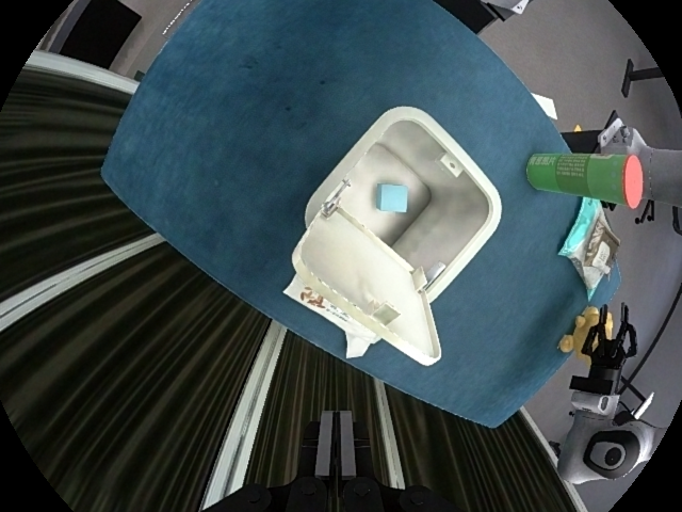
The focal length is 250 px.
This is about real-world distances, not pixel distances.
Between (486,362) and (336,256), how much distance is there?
1.641 ft

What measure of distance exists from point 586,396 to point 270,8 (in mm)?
811

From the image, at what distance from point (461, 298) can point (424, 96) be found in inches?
13.36

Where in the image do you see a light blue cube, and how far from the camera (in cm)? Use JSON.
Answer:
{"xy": [399, 202], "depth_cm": 32.3}

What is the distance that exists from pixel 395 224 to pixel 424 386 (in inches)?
14.03

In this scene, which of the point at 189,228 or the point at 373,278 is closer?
the point at 373,278

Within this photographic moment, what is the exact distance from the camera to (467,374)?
0.474 meters

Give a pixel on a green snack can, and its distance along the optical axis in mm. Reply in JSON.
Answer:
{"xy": [565, 171], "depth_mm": 254}

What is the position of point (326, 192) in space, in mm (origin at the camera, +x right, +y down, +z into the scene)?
(-11, -49, 192)

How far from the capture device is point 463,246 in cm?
23.1

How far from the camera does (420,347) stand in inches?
6.10

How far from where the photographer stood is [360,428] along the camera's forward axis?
0.094 m

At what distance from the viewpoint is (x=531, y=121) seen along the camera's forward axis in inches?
12.57

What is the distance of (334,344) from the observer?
0.432 meters

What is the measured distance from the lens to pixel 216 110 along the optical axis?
31.1 cm

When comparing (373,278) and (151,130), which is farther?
(151,130)

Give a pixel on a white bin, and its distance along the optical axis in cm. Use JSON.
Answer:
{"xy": [448, 227], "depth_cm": 27.7}

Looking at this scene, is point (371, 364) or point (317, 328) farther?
point (371, 364)

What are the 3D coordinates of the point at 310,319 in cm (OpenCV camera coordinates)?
(-5.1, 10.6, 41.6)

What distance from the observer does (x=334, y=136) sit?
33.2cm
